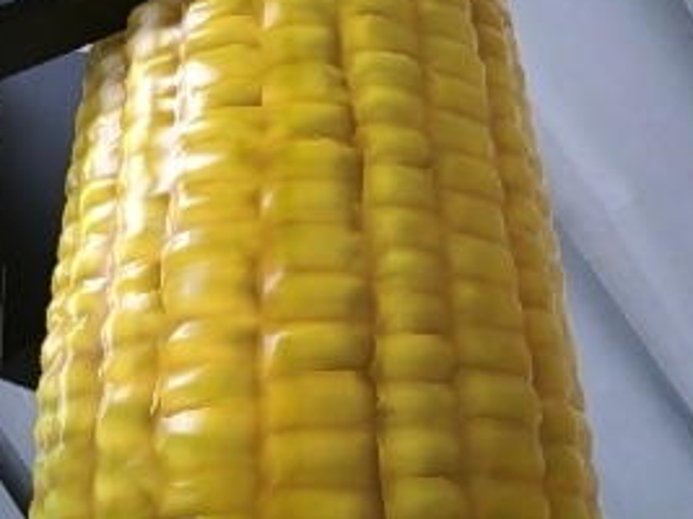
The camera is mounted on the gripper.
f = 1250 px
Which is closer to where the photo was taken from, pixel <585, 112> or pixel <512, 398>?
pixel <512, 398>

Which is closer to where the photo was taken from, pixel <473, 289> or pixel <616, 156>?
pixel <473, 289>

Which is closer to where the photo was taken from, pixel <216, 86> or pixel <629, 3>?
pixel <216, 86>

